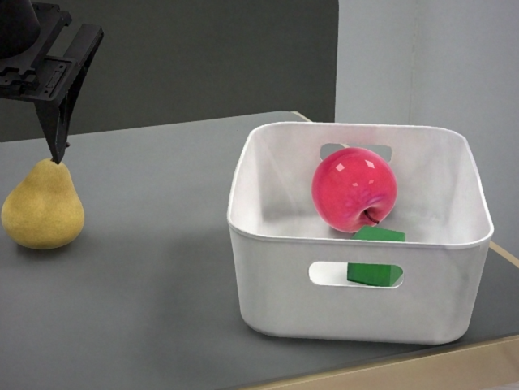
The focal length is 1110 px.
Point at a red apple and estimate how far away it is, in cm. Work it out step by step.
Position in the image: (362, 190)
Edge pixels: (313, 203), (394, 174)
Apparent size = sqrt((394 - 313)^2 + (203 - 174)^2) = 86 px
Physical size ≈ 8.1 cm
Depth = focal length * physical size / apparent size = 1110 * 8.1 / 86 = 104.5 cm
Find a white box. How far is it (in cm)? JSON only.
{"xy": [435, 182], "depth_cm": 109.5}
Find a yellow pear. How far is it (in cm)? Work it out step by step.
Position in the image: (50, 199)
Edge pixels: (18, 243), (72, 182)
Apparent size = sqrt((72 - 18)^2 + (243 - 182)^2) = 81 px
Physical size ≈ 7.4 cm
Depth = focal length * physical size / apparent size = 1110 * 7.4 / 81 = 101.4 cm
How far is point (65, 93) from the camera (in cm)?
92.1
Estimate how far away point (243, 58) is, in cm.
155.9
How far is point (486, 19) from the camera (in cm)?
233.7
